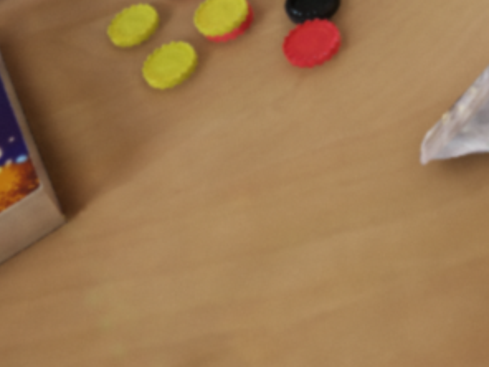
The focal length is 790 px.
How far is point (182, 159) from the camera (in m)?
0.402
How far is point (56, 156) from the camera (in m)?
0.431
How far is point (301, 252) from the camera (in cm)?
34.6
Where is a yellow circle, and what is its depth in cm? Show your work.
Pixel: (212, 12)
Opposite edges: (198, 28), (244, 0)
Span in the image = √((244 - 198)² + (28 - 0)²) = 54 px
Physical span ≈ 3.1 cm
Distance from the camera = focal length · physical span / span in the image = 790 · 3.1 / 54 = 45.4 cm
